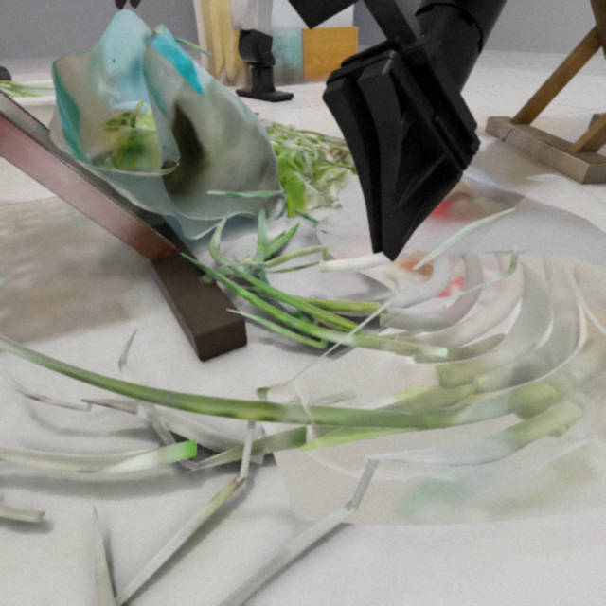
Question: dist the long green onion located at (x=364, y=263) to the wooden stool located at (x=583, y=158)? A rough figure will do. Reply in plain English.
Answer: Approximately 41 cm.

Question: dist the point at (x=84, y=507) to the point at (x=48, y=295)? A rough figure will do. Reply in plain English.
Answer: Approximately 20 cm.

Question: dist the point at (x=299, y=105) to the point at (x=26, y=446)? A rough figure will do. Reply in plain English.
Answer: Approximately 102 cm.

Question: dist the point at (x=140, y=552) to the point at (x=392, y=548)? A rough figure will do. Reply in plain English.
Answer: Approximately 10 cm.

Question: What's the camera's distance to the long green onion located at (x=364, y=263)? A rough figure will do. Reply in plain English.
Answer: The camera is 28 cm from the long green onion located at (x=364, y=263).

